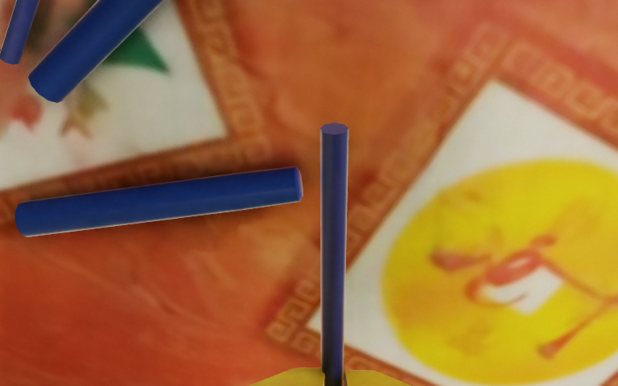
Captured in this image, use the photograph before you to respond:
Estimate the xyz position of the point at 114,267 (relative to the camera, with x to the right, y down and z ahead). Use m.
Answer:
(-0.041, 0.016, 0.133)

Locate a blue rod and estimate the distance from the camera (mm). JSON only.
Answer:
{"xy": [119, 22], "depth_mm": 99}

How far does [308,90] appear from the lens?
11.1cm

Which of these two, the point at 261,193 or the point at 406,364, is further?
the point at 406,364

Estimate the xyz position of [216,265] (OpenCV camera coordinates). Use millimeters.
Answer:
(-19, 15, 132)

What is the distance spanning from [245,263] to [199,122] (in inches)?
1.28

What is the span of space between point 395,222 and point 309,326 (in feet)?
0.107

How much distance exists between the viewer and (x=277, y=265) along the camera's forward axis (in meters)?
0.131

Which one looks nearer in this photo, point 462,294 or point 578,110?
point 578,110

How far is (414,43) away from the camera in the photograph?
0.106 metres

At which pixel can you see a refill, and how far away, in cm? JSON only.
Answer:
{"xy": [332, 136], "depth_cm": 7.0}

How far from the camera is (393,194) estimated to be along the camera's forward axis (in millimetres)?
121

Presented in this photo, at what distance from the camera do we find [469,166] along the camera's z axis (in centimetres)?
11.7

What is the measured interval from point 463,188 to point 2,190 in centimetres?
8.9

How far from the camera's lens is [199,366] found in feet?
0.484

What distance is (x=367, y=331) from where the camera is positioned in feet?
0.458

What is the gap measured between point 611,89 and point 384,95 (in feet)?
0.127

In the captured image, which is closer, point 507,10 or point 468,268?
point 507,10

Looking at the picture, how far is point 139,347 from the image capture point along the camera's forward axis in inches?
5.71
